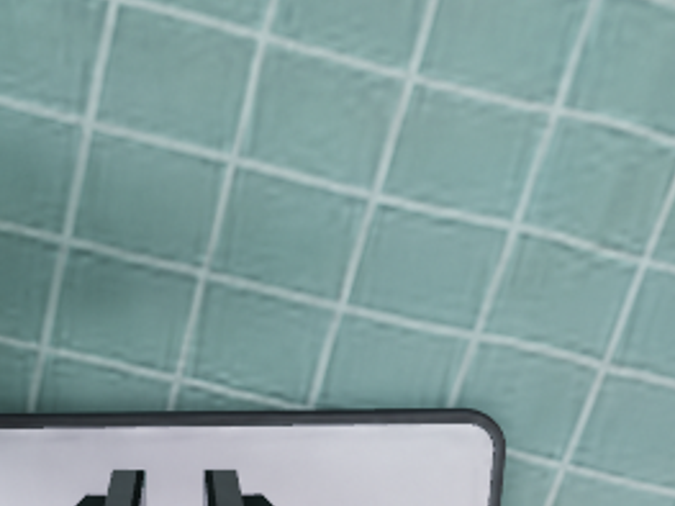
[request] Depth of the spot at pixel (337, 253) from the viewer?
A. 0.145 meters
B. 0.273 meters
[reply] B
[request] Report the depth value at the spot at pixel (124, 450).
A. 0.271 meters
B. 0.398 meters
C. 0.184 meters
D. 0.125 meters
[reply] A
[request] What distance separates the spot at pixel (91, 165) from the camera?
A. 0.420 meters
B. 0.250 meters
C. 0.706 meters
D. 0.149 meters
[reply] B
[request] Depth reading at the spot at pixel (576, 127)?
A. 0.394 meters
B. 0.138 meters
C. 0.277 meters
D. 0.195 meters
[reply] C
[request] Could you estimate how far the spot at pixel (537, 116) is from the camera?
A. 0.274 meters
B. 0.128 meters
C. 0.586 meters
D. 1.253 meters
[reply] A
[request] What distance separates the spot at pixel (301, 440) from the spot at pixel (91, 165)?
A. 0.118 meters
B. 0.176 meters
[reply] A
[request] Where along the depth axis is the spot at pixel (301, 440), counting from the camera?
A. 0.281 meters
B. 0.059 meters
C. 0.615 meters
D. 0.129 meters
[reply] A
